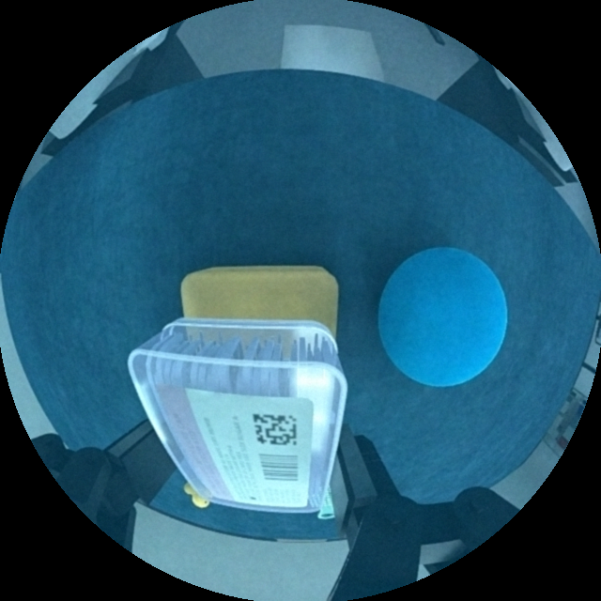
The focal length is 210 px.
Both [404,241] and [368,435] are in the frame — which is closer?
[404,241]

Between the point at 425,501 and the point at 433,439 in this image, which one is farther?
the point at 425,501

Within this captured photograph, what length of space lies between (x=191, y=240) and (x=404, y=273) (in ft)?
0.362

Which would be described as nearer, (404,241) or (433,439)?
(404,241)

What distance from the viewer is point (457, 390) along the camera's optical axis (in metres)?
0.132

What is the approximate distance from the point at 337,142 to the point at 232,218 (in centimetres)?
7.3

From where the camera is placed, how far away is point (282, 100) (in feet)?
0.277

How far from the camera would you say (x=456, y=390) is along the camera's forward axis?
13.2cm

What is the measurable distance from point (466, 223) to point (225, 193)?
150 millimetres

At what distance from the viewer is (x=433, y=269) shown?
0.211ft

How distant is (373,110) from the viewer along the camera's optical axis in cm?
8.5

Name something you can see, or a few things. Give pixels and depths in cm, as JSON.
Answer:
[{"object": "blue ball", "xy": [463, 309], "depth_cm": 5.4}, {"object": "clear plastic box", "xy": [278, 420], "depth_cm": 4.4}]

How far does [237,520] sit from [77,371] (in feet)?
1.144

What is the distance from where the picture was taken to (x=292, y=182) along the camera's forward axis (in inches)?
3.87

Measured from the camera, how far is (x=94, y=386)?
13.7cm

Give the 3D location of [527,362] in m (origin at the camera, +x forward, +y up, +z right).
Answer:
(0.131, -0.072, 0.263)

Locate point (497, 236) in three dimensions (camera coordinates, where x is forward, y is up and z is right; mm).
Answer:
(102, 48, 147)

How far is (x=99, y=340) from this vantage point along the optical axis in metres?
0.123
